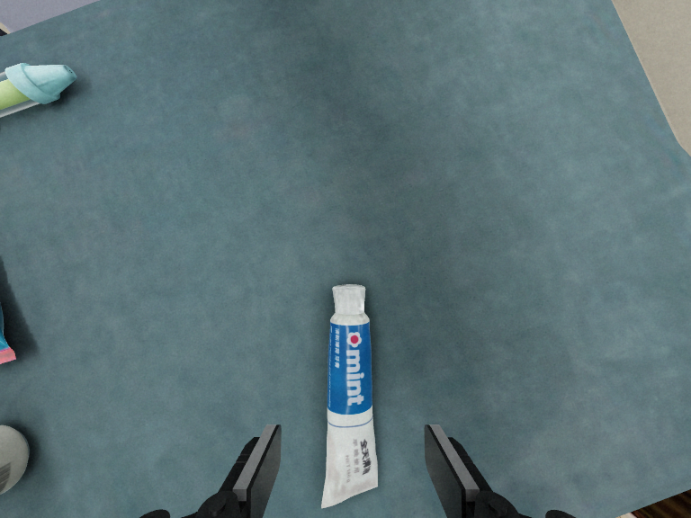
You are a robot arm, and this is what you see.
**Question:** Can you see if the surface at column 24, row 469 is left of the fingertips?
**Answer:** yes

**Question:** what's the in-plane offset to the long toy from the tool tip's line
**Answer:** 322 mm left; 275 mm up

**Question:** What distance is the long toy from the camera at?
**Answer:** 226 mm

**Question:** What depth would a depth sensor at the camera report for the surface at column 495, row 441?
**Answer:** 226 mm

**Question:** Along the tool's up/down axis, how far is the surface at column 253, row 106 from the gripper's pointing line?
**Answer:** 272 mm up

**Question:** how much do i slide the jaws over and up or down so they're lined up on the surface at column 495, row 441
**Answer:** 147 mm right; 82 mm down

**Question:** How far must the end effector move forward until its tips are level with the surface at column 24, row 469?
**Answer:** 109 mm

